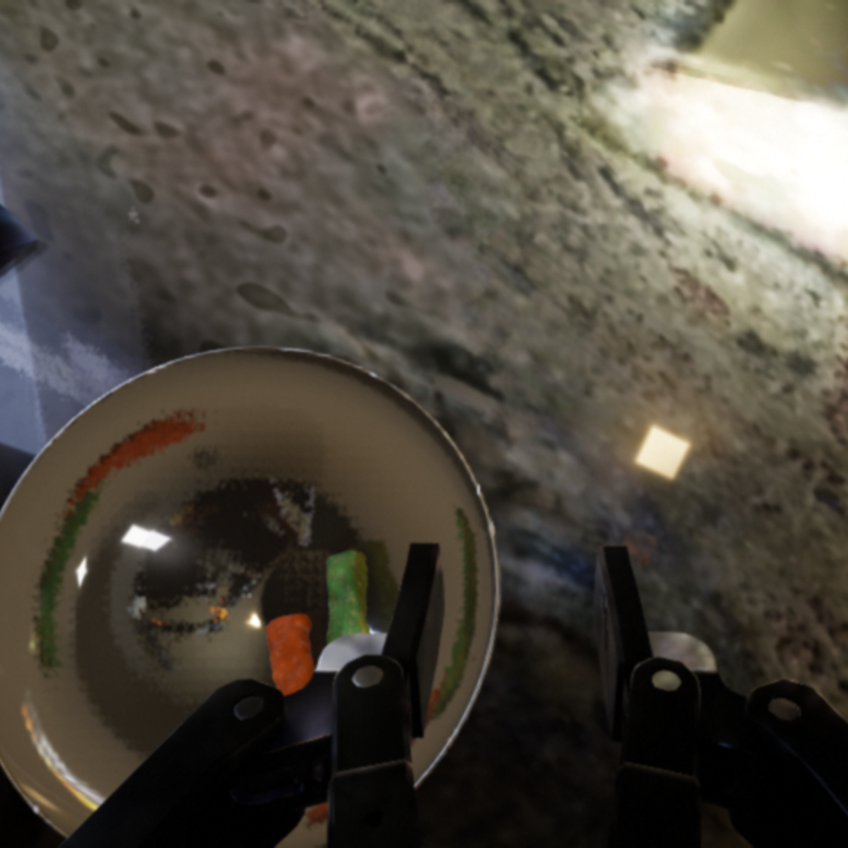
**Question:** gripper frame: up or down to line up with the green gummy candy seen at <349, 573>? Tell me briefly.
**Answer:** It's down in the gripper's frame.

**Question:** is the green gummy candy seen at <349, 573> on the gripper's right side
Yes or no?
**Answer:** no

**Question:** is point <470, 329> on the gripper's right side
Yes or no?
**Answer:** no

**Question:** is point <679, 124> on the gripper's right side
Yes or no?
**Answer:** yes

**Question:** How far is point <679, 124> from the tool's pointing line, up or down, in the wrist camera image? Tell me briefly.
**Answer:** Offset is 91 mm up.

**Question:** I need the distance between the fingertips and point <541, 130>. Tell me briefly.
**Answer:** 184 mm.

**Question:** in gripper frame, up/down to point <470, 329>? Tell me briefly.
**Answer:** Roughly 27 mm up.

